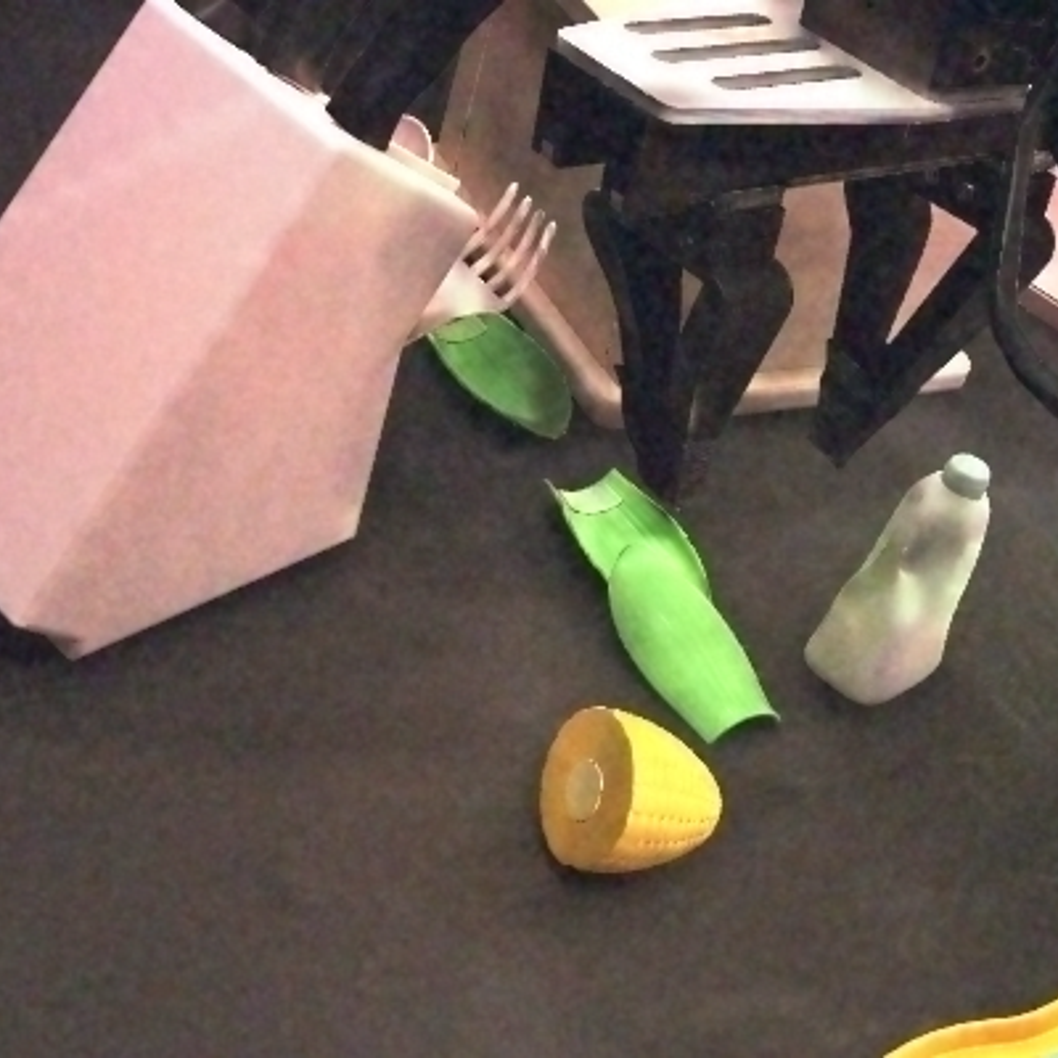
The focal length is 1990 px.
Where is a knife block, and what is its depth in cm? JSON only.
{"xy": [183, 286], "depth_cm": 44.6}
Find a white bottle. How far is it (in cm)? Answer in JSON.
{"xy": [927, 554], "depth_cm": 52.6}
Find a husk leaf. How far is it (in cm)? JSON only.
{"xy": [673, 641], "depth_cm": 52.8}
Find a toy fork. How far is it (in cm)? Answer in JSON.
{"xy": [450, 305], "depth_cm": 51.4}
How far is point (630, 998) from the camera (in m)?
0.448
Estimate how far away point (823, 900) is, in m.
0.486
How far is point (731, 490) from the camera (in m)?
0.606
